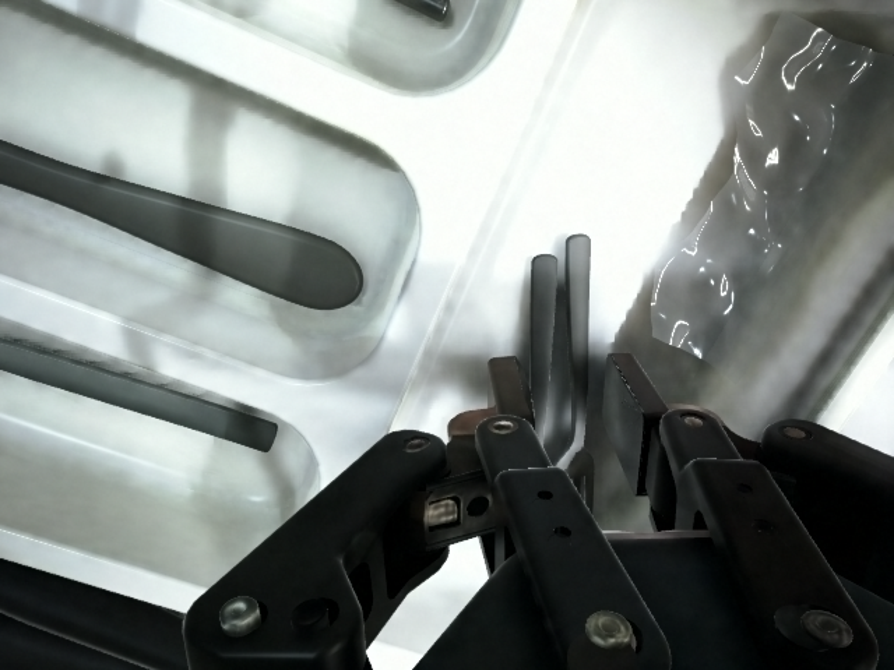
What lateral offset separates point x=324, y=229 from the gripper's fingertips in centimeters? Number only. Use signs: + is left. Answer: 6.2
Relative to my gripper, is point x=84, y=74 on the left or the right? Answer: left
Where does point x=655, y=175 sit, left or right, with respect to the gripper? Answer: right
Along the gripper's forward direction, how far do the fingertips have left to point x=84, y=74 in centimeters? Number only. Answer: 0.7
Give me the depth of point x=324, y=229. Give it in centimeters. Number only. Answer: 16.3
